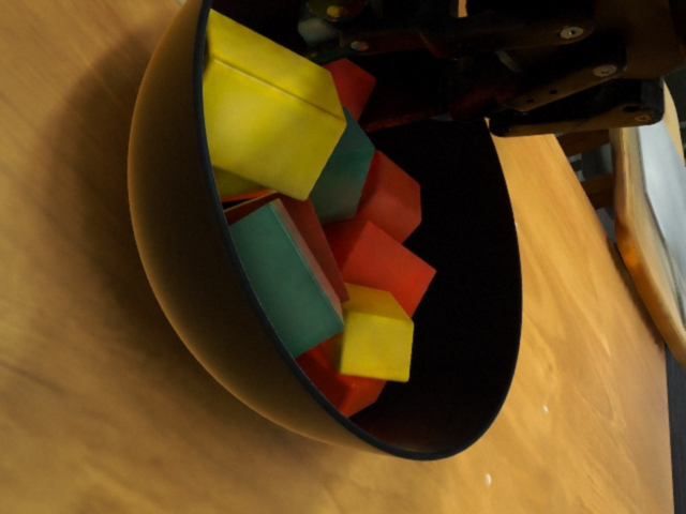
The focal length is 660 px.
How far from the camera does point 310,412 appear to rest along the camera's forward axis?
0.161 meters

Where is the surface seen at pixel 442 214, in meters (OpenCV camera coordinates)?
(0.044, -0.019, 0.291)

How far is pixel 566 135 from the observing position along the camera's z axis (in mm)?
1067

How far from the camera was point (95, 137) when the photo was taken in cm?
20.2

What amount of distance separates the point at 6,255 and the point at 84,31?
0.080m

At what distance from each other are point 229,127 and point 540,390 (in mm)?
331

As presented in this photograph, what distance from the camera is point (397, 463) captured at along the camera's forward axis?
11.27 inches

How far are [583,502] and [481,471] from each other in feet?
0.474

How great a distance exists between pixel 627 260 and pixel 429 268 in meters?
0.463

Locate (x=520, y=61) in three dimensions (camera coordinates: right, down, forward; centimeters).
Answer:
(5.3, -5.8, 19.6)

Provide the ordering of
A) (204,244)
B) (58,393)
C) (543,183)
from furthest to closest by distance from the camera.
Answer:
(543,183) → (58,393) → (204,244)

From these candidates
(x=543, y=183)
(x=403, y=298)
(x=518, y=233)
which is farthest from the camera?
(x=543, y=183)

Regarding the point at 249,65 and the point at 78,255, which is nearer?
the point at 249,65

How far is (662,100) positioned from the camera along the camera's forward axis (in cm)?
22.1

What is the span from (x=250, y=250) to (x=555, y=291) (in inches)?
15.01

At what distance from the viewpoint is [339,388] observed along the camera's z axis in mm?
209

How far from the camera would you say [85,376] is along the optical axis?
0.594 feet

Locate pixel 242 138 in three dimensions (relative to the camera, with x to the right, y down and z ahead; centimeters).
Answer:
(-2.6, -3.0, 16.8)

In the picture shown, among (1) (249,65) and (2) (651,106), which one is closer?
(1) (249,65)

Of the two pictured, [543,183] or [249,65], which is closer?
[249,65]

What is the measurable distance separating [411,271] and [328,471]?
83mm

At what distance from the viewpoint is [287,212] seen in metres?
0.200

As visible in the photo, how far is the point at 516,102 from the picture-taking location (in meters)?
0.210
